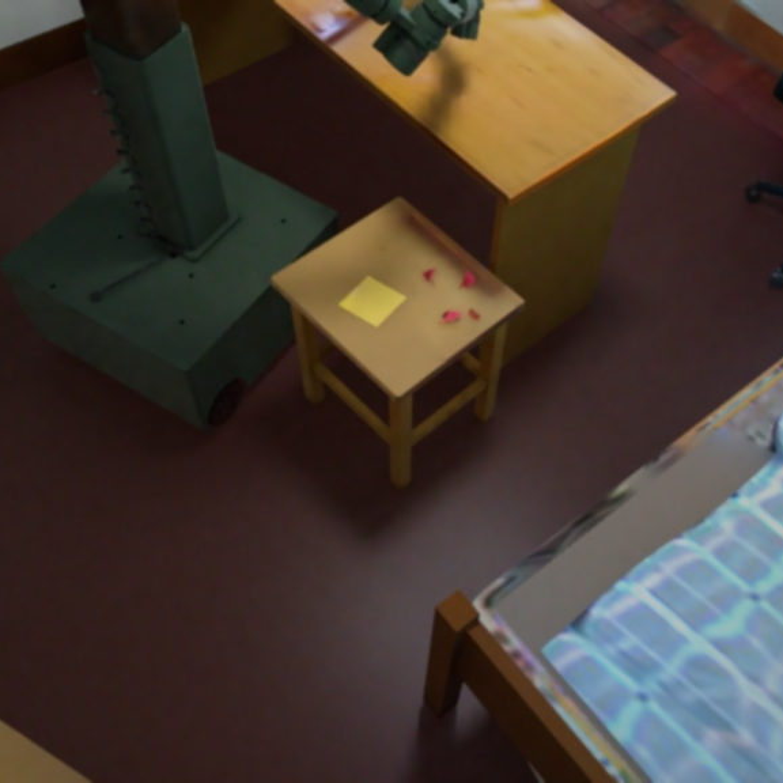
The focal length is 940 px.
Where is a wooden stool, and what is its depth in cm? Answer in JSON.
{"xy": [393, 362], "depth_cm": 191.1}
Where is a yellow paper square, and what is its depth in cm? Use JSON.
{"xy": [359, 302], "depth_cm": 198.1}
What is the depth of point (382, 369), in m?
1.90
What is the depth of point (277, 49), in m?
3.09
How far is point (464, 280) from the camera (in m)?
2.04
